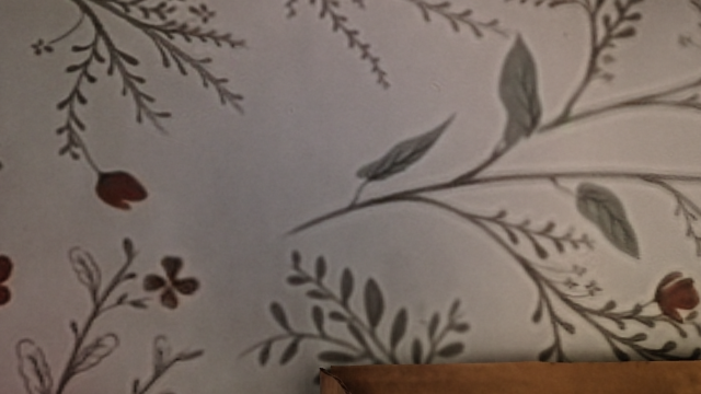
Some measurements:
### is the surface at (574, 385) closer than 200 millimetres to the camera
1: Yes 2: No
1

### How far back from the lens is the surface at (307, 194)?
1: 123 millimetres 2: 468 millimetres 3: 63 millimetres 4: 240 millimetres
1

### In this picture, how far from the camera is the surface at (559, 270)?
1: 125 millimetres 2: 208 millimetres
1

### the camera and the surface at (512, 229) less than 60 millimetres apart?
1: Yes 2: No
2

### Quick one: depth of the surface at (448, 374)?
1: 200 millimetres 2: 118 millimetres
2

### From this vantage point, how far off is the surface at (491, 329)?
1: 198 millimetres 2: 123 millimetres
2

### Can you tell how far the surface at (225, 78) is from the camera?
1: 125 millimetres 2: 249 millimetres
1

